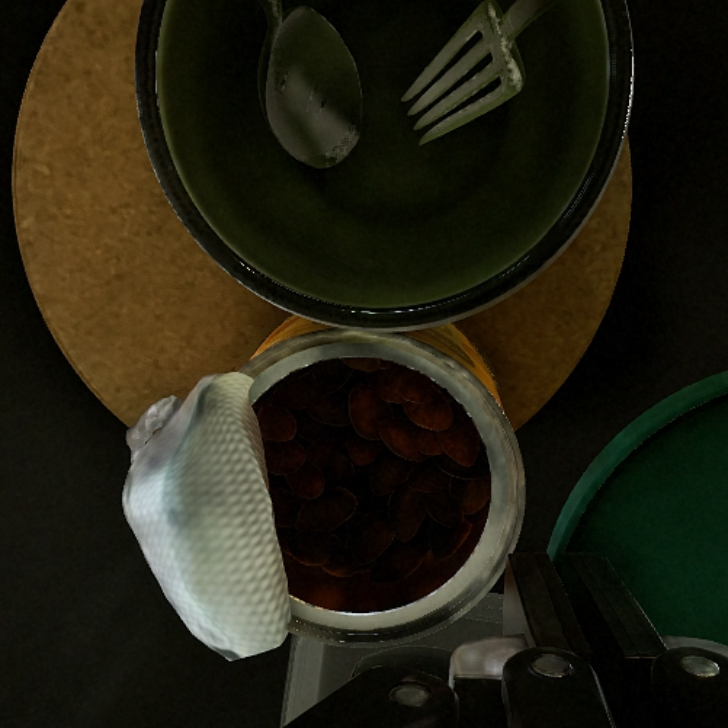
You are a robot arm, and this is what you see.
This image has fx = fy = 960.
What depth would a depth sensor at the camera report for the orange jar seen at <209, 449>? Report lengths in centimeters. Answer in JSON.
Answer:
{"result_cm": 23.3}
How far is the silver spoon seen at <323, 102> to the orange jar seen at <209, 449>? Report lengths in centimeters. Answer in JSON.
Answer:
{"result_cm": 10.1}
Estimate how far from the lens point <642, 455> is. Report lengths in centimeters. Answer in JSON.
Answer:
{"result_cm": 16.3}
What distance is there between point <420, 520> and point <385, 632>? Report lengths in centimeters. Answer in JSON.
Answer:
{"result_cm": 3.6}
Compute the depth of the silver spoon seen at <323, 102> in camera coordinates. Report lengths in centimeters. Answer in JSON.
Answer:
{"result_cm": 26.4}
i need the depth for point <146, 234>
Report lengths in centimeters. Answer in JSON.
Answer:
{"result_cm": 29.1}
